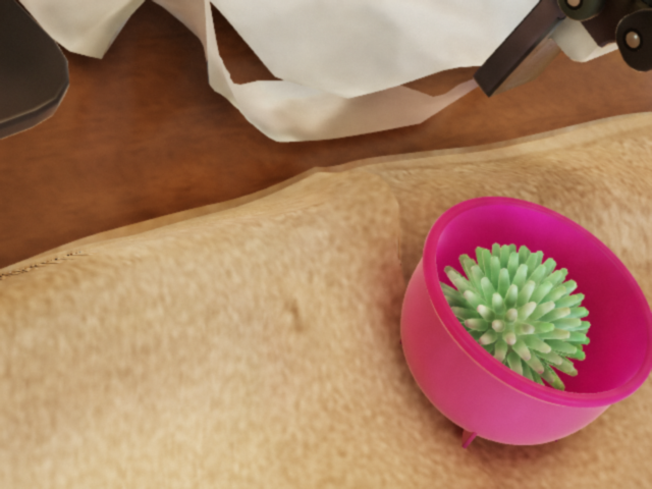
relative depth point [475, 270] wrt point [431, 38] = -10 centimeters
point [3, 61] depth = 31 centimeters
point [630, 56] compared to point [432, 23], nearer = Point [630, 56]
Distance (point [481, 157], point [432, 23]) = 4 centimeters
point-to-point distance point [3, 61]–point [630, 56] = 16 centimeters
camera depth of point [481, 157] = 47 centimeters
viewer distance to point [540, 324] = 38 centimeters
